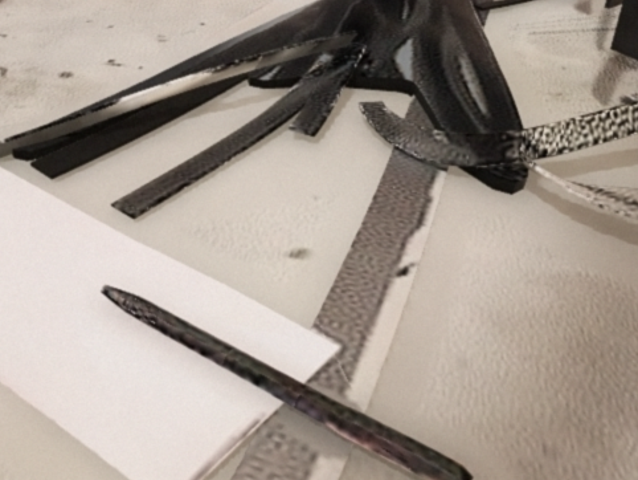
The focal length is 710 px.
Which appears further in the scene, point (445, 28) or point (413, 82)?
point (445, 28)

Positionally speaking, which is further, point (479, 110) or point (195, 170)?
point (479, 110)

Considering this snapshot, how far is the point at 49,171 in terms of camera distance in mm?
297

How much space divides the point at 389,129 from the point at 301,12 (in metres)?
0.161

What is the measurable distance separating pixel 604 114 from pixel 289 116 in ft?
0.460

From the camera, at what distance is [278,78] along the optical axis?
0.386 m

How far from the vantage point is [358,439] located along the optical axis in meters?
0.198

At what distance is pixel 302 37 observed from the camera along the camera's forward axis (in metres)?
0.420

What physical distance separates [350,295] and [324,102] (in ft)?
0.450

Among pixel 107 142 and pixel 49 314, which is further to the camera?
pixel 107 142

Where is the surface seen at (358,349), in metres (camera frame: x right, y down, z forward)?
(0.013, 0.036, 0.235)

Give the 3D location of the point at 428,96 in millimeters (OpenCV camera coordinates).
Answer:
(55, -73, 379)

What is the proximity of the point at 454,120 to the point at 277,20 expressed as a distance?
15.8 cm

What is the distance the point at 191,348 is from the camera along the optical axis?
0.718 feet

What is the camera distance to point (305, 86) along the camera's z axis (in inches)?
14.67

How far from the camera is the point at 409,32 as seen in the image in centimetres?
41.4

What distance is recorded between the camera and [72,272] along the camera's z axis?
250 millimetres

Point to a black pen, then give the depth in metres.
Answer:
(309, 403), 0.204 metres
